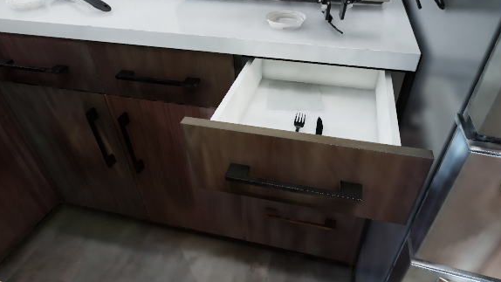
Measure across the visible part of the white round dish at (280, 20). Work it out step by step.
Real size ≈ 8.9 cm
Edges: (267, 20), (304, 20)
Apparent size = 304 - 267 = 37 px
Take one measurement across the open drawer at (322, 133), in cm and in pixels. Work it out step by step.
Real size ≈ 36.0 cm
Edges: (213, 114), (433, 154)
Apparent size = √((433 - 213)² + (154 - 114)²) = 224 px
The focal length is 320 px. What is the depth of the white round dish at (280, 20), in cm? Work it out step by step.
Depth = focal length · real size / apparent size = 320 · 8.9 / 37 = 77.0 cm
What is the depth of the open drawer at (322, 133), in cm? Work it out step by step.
Depth = focal length · real size / apparent size = 320 · 36.0 / 224 = 51.4 cm
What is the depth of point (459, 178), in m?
0.400
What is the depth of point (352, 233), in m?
0.999
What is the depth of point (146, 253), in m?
1.235
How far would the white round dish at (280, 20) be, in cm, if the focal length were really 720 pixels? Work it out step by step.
Depth = focal length · real size / apparent size = 720 · 8.9 / 37 = 173.2 cm
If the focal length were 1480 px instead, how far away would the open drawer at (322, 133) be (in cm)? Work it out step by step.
Depth = focal length · real size / apparent size = 1480 · 36.0 / 224 = 237.9 cm
